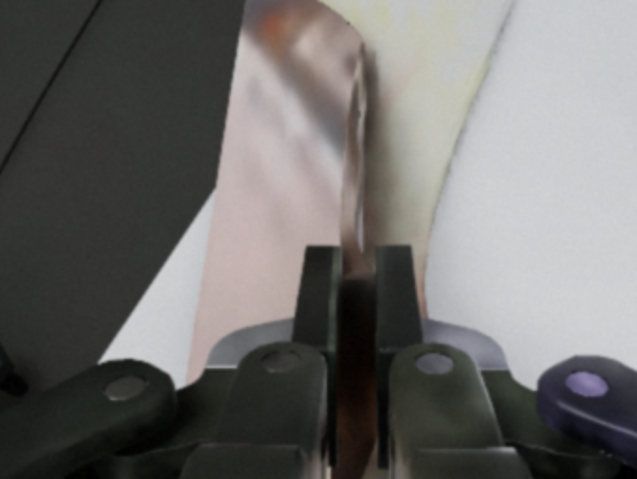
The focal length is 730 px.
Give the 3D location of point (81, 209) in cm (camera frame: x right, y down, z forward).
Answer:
(-41.2, -5.4, 129.9)

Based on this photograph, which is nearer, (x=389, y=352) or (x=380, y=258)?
(x=389, y=352)

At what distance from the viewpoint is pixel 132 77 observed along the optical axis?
55.18 inches

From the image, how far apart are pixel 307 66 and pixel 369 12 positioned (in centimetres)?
3.4

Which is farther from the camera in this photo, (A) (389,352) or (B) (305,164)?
(B) (305,164)

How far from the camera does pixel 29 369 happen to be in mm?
1188

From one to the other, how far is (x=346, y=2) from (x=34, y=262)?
1133 millimetres

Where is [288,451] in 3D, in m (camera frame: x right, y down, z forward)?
(-0.003, 0.021, 0.075)

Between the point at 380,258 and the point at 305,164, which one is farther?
the point at 305,164

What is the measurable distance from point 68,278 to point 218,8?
0.572m

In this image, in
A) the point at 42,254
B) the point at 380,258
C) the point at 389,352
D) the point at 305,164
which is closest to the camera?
the point at 389,352

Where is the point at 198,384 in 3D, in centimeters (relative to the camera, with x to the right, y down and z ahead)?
(-1.7, 2.0, 10.3)

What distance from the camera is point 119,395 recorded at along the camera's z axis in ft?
0.300

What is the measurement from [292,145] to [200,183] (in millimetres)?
972

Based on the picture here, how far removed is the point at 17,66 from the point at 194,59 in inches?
18.79

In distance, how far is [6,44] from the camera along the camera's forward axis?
1.643m

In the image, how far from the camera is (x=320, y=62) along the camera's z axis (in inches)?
10.30

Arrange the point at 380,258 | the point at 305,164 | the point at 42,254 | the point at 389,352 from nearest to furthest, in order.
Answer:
the point at 389,352
the point at 380,258
the point at 305,164
the point at 42,254

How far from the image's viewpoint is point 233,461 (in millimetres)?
74

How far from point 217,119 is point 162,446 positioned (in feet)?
3.921

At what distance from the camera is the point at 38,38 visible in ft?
5.248

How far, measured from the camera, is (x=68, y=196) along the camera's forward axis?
1329mm

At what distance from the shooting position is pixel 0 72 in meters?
1.602
